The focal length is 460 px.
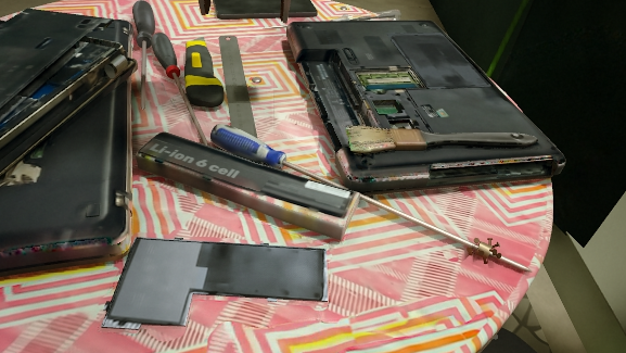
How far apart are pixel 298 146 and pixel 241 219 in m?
0.12

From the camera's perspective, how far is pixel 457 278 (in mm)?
370

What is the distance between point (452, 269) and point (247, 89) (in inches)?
12.73

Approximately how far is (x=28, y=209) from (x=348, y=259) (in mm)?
251

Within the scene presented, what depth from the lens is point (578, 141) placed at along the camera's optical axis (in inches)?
44.12

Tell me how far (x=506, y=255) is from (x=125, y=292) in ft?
1.01

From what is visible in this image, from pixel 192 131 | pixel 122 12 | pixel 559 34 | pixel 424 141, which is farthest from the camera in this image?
pixel 559 34

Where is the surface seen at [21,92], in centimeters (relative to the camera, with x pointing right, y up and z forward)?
(-27.8, 8.0, 43.6)

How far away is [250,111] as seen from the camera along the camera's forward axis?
0.52m

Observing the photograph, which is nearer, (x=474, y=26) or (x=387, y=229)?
(x=387, y=229)

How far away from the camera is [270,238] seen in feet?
1.26

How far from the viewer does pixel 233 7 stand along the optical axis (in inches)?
28.34

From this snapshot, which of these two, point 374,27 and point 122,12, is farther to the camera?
point 122,12

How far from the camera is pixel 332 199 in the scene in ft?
1.29

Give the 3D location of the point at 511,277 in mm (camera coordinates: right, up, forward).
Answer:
(163, -83, 376)

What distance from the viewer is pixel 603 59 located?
1037 millimetres

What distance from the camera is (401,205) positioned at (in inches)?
16.86
